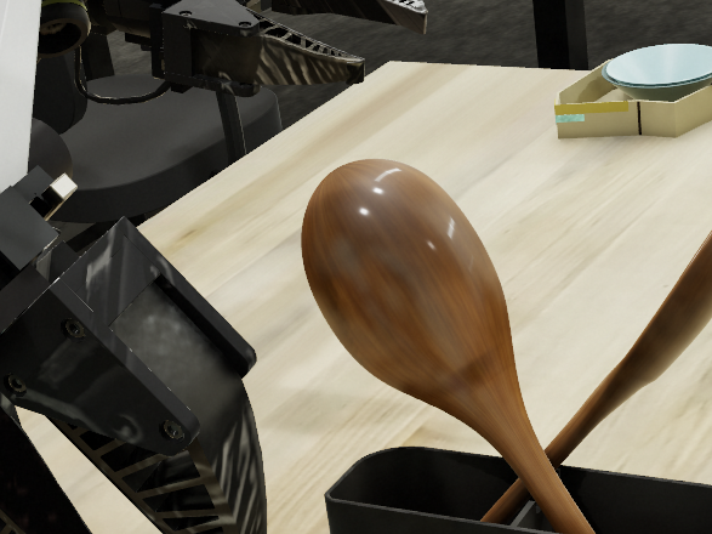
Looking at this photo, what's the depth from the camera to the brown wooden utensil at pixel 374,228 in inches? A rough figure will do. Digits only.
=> 23
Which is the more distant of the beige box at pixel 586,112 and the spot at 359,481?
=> beige box at pixel 586,112
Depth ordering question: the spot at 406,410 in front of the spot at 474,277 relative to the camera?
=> Nope
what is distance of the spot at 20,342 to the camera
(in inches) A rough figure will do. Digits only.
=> 16
